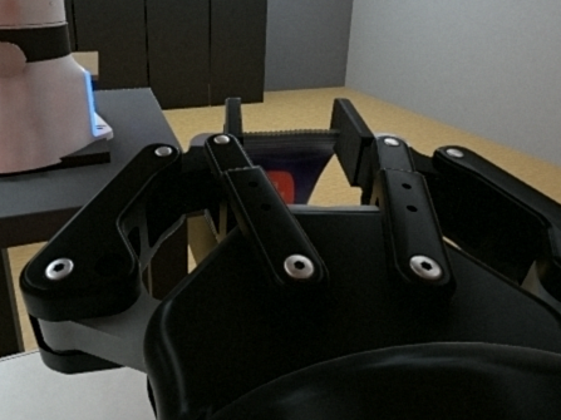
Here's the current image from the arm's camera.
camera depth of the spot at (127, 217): 9.5 cm
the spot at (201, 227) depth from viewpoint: 43.9 cm
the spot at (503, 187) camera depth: 11.7 cm
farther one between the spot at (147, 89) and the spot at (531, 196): The spot at (147, 89)
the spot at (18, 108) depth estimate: 32.7 cm
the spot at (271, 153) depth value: 17.0 cm
